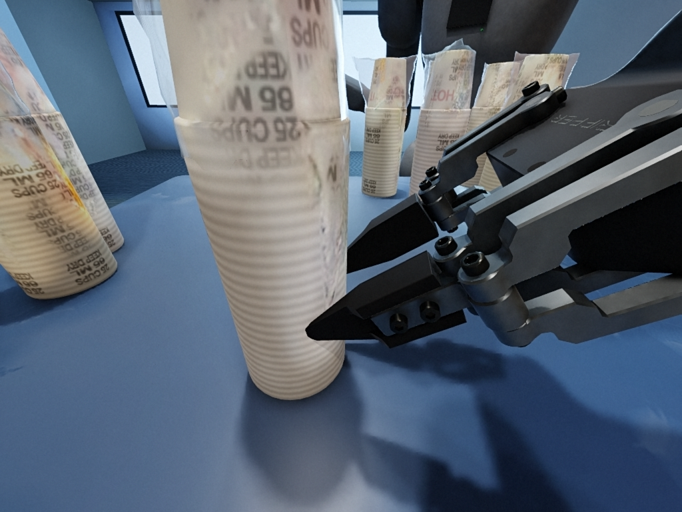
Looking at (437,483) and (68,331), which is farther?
(68,331)

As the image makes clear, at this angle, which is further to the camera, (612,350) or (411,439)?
(612,350)

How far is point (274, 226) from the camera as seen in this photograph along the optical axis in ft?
0.255

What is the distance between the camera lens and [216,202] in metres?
0.076

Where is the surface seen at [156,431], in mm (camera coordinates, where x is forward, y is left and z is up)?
(118, 85, -80)

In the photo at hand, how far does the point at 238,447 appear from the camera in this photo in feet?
0.369

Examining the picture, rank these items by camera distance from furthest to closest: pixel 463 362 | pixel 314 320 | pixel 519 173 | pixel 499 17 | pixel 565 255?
pixel 499 17 → pixel 463 362 → pixel 314 320 → pixel 519 173 → pixel 565 255

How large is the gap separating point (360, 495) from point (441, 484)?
0.107 feet

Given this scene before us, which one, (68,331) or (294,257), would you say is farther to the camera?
(68,331)

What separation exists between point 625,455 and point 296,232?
0.168m

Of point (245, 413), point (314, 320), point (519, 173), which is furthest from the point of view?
point (245, 413)

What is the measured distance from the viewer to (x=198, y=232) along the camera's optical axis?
0.950ft

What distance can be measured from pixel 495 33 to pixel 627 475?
1.916ft

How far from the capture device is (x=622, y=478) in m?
0.104

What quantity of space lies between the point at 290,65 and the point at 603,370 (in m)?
0.212

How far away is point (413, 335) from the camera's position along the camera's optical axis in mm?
80

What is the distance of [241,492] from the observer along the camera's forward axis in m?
0.100

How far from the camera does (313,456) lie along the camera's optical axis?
0.110m

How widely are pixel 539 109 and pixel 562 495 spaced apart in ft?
0.474

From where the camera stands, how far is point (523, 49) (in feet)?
1.427

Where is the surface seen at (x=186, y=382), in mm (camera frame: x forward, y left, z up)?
(138, 83, -68)

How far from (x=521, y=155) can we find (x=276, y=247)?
3.25 inches

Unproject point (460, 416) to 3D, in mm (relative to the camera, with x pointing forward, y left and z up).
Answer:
(124, -58, -77)
